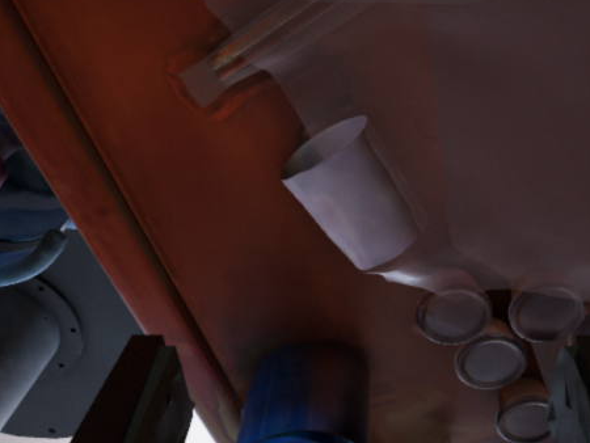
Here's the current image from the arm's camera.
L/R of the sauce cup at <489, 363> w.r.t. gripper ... right
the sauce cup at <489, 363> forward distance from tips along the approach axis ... 19 centimeters
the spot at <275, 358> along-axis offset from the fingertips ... 20 centimeters
